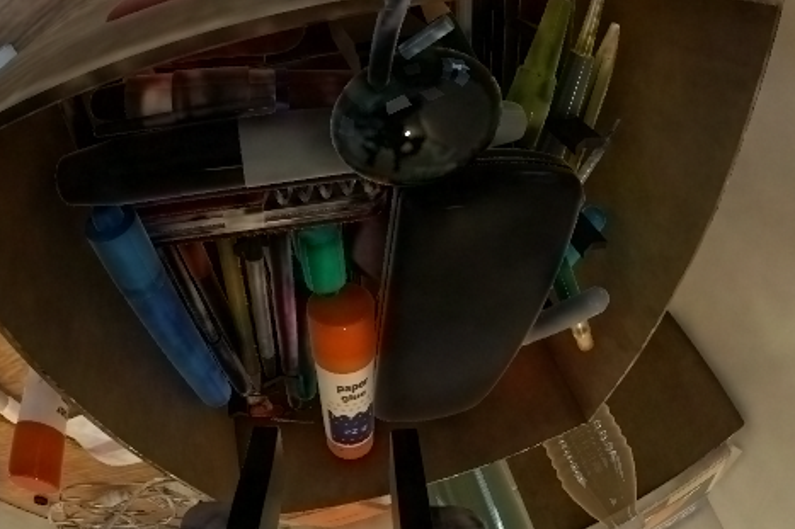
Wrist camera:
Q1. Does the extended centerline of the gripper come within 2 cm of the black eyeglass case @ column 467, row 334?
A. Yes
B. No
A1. B

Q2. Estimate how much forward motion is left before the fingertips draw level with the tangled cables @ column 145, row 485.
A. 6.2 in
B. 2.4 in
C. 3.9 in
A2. A

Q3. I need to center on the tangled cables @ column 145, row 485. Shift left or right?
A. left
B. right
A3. A

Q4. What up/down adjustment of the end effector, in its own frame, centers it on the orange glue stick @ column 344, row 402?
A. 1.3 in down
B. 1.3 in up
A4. A

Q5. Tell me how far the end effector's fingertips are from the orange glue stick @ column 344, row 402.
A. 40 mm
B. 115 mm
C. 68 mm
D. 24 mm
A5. C

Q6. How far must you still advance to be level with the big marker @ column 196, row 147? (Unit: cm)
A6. 1.0 cm

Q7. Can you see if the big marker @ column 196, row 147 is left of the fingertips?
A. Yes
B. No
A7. A

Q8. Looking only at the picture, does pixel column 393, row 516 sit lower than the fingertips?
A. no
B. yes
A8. B

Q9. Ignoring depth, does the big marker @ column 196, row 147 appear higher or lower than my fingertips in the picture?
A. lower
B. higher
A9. B

